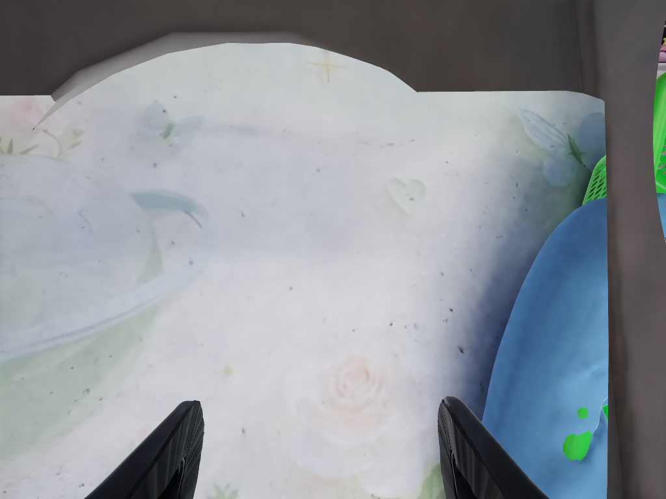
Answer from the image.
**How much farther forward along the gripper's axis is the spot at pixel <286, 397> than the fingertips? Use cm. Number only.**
10.2

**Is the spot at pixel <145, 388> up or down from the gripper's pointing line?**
down

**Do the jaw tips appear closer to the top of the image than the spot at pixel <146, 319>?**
no

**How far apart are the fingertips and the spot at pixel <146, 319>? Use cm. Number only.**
18.7

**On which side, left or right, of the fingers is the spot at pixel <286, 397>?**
left

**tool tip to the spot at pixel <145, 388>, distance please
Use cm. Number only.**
18.1

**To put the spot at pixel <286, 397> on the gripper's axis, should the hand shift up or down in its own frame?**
down

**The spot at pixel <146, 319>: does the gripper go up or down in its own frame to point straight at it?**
down

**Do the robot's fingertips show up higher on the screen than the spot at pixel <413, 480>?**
yes

